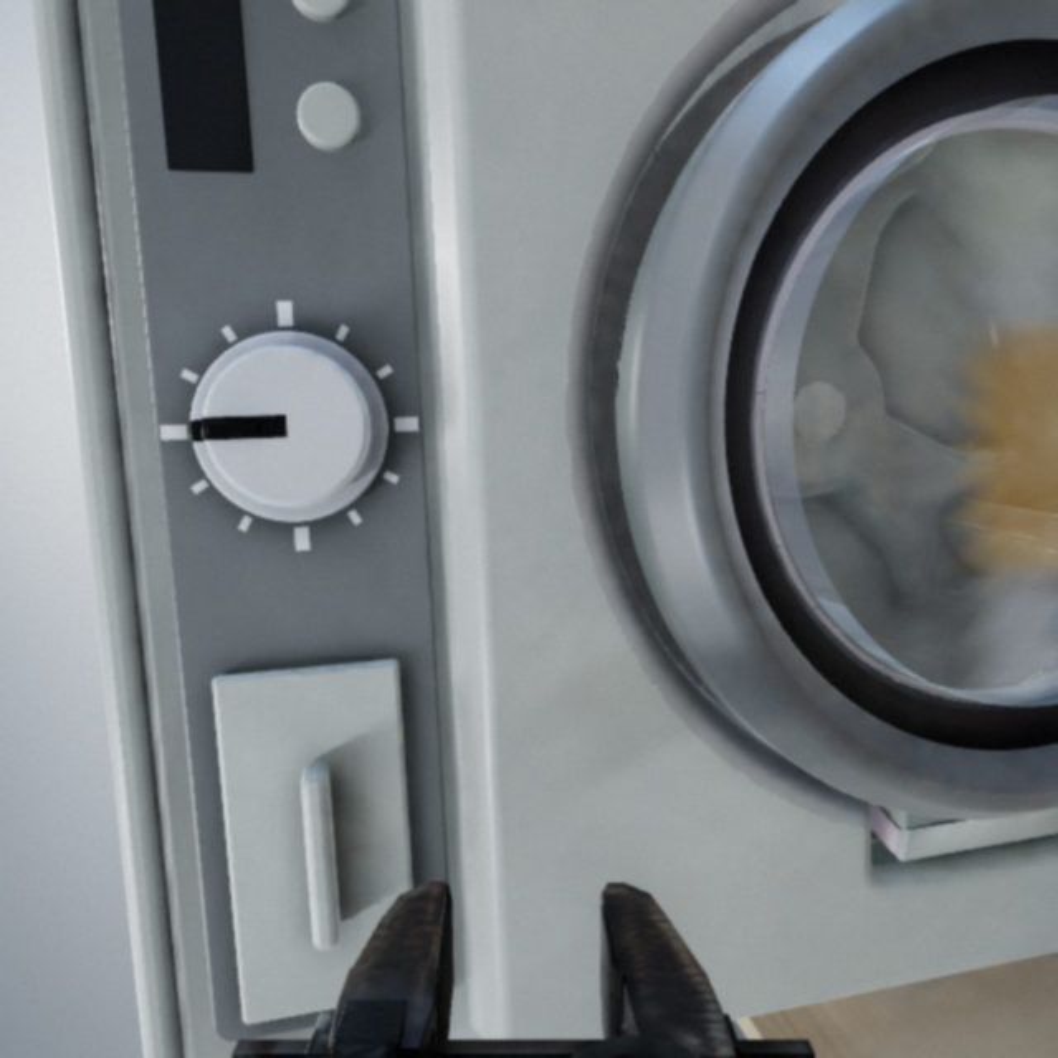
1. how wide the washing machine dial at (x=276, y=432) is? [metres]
Approximately 0.049 metres.
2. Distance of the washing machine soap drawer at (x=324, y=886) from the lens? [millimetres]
The camera is 201 millimetres from the washing machine soap drawer at (x=324, y=886).
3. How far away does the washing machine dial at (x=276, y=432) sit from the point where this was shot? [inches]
About 7.2 inches from the camera.
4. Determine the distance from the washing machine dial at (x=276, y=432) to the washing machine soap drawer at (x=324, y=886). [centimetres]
Close to 12.0 centimetres.
